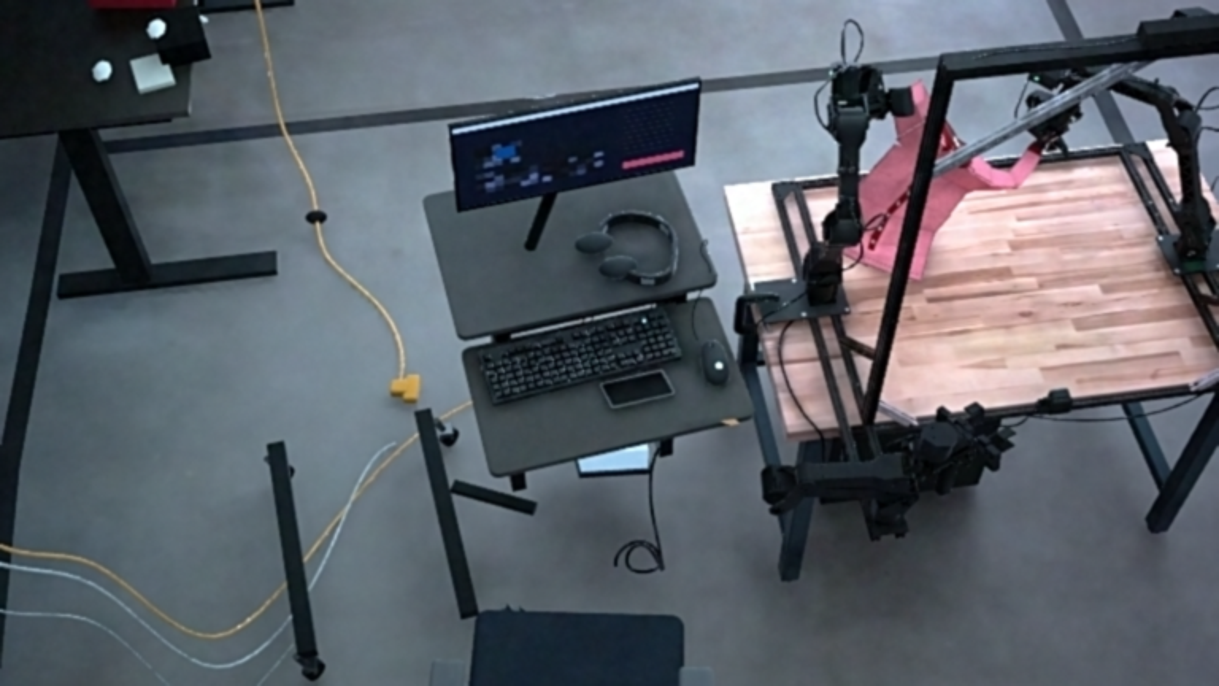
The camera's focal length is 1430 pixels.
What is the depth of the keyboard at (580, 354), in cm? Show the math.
True size ≈ 43.9 cm
Edge pixels: (485, 379), (672, 332)
Size in pixels = √((672 - 485)² + (379 - 332)²) = 193 px
Depth = focal length · true size / size in pixels = 1430 · 43.9 / 193 = 325.3 cm
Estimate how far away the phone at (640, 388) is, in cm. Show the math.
True size ≈ 14.9 cm
Edge pixels: (604, 397), (669, 382)
Size in pixels = √((669 - 604)² + (397 - 382)²) = 67 px
Depth = focal length · true size / size in pixels = 1430 · 14.9 / 67 = 318.0 cm
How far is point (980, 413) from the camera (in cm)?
295.4
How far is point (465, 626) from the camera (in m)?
3.807
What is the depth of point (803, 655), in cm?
374.8
